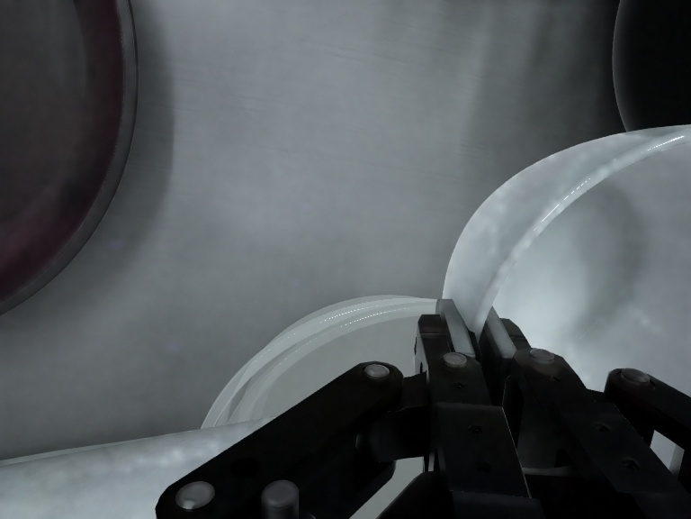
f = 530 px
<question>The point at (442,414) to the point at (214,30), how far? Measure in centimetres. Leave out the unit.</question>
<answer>27.8</answer>
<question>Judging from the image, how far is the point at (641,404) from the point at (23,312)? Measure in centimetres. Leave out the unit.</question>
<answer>35.3</answer>
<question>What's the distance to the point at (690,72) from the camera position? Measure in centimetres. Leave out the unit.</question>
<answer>25.9</answer>
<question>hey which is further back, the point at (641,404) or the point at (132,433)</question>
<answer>point at (132,433)</answer>
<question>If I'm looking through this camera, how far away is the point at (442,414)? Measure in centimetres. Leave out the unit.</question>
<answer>9.5</answer>
